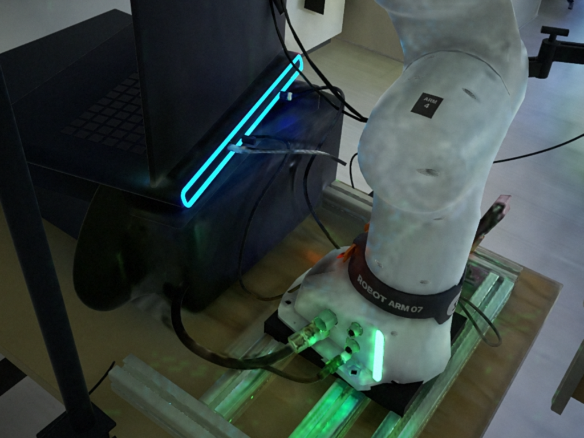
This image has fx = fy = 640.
Which is nearer to us in this shot, pixel [448, 17] or pixel [203, 338]?
Answer: pixel [448, 17]
how far away is pixel [309, 355] from the camera in this shot
Report lengths in inches.
Answer: about 31.0 in
What's the distance between pixel [325, 321] and pixel [377, 356]? Report lengths in inches.
Answer: about 2.9 in
Calculate the distance from pixel [448, 17] to pixel [203, 338]. Report lengths in inches.
Answer: about 20.6 in
how far is it pixel [542, 302] to pixel [309, 355]
Report lengths in inches.
Answer: about 15.1 in
